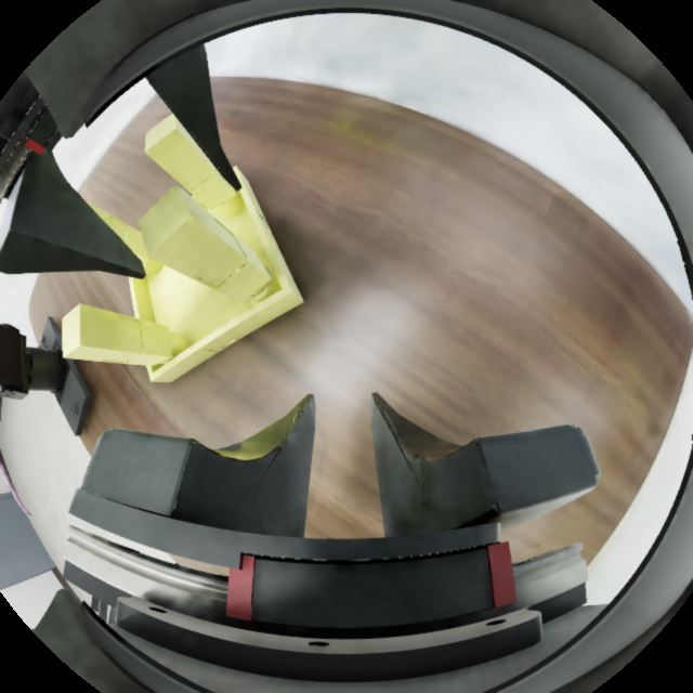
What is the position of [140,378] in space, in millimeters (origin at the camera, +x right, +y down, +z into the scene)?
(-231, 36, 270)

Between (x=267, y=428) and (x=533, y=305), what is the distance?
0.231 metres

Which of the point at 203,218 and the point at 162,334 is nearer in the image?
the point at 203,218

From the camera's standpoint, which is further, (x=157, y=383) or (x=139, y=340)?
(x=157, y=383)

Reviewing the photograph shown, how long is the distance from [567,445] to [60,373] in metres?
0.505

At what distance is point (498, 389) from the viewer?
21.3cm

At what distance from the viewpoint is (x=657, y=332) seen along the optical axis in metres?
0.184

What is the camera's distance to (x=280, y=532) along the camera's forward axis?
0.073m

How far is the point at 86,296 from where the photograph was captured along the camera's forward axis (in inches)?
12.12

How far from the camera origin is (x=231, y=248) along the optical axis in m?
0.151

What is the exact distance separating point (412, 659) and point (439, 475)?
3.2cm

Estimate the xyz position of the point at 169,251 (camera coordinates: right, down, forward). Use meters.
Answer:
(-0.088, -0.047, 0.121)

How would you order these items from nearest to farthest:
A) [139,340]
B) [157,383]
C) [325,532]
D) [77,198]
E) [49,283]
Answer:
[77,198] → [139,340] → [325,532] → [157,383] → [49,283]

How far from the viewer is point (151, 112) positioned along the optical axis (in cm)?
35.0

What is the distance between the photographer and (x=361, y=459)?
224 millimetres

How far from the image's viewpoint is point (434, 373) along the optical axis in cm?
22.3

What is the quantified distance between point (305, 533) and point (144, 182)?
0.495m
